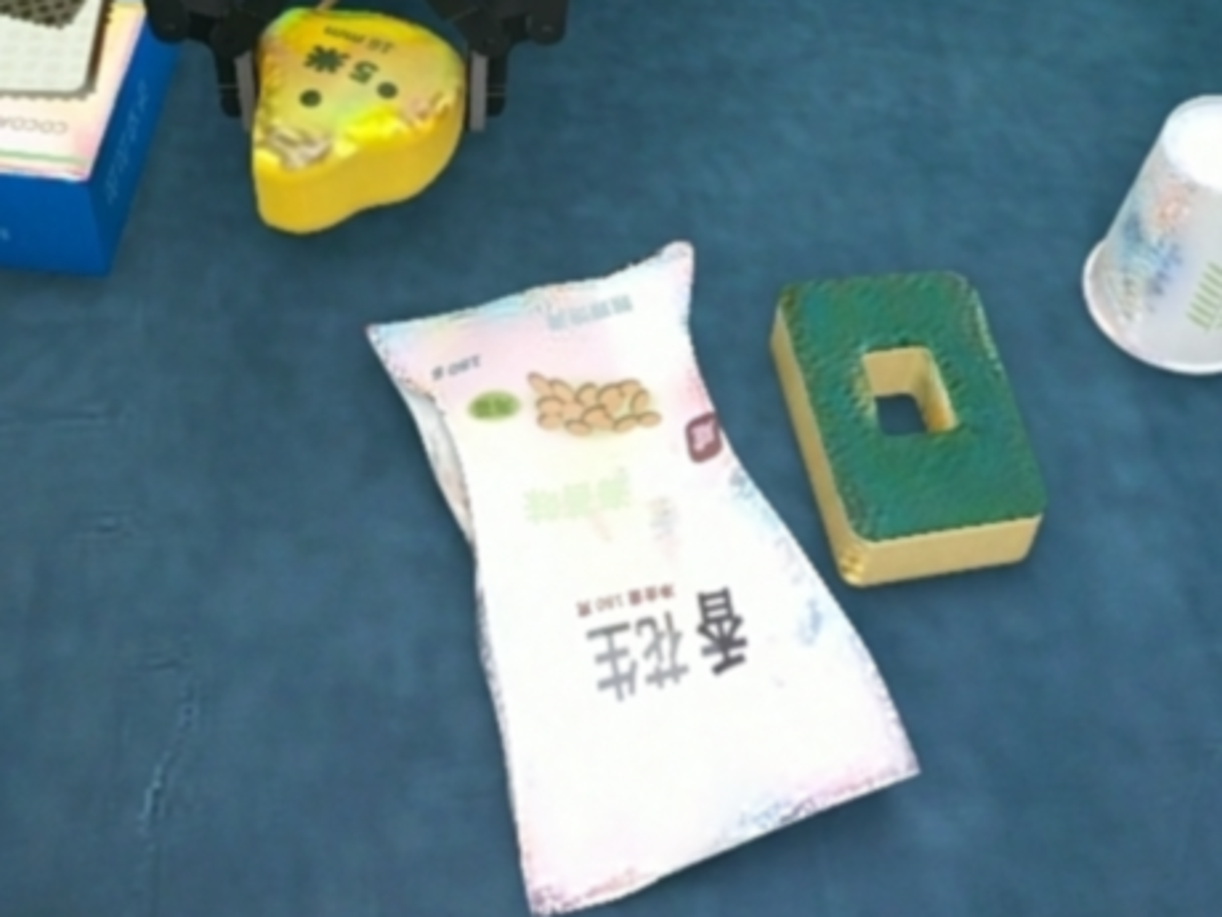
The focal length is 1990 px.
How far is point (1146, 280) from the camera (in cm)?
72.3
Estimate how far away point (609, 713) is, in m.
0.599
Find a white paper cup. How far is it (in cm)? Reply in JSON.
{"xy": [1186, 267], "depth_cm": 70.9}
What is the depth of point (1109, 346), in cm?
74.7
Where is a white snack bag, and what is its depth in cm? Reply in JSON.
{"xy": [612, 668], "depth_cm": 60.2}
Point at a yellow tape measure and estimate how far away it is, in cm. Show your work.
Location: (317, 163)
Opposite edges: (257, 106), (461, 127)
Apparent size = √((461 - 257)² + (127 - 106)²) = 205 px
True size ≈ 6.8 cm
Distance = focal length · true size / apparent size = 1990 · 6.8 / 205 = 66.0 cm
